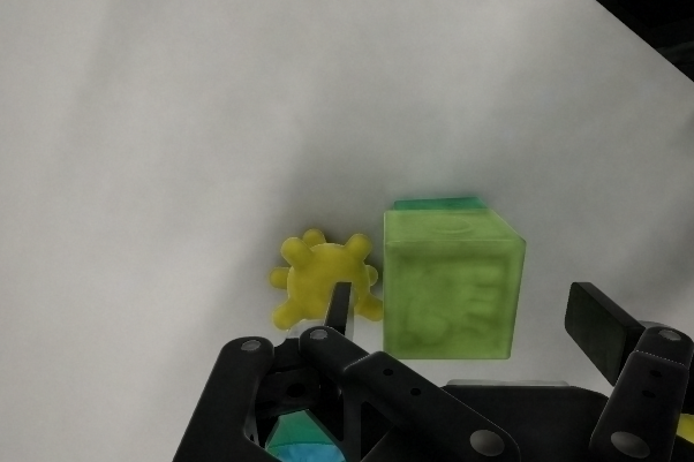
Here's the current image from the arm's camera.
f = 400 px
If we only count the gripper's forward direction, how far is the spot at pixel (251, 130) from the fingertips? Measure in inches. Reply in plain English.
In the pointing direction, the distance still to close between the jaws and the spot at pixel (251, 130) is 3.7 inches.
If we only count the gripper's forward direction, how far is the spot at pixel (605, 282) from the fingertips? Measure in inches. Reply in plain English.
In the pointing direction, the distance still to close between the jaws and the spot at pixel (605, 282) is 3.7 inches.
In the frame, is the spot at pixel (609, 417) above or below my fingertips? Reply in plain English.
The spot at pixel (609, 417) appears below the fingertips in the frame.
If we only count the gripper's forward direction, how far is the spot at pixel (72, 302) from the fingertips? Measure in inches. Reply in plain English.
In the pointing direction, the distance still to close between the jaws and the spot at pixel (72, 302) is 3.7 inches.
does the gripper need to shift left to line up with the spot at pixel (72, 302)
yes
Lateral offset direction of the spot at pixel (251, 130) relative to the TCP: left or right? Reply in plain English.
Relative to the end effector, the spot at pixel (251, 130) falls on the left.
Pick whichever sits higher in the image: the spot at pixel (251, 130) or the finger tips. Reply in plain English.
In the image, the spot at pixel (251, 130) appears higher than the finger tips.
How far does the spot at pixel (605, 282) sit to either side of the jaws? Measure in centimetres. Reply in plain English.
Lining my fingers up with the spot at pixel (605, 282) takes a sideways move of 12.3 centimetres to the right.
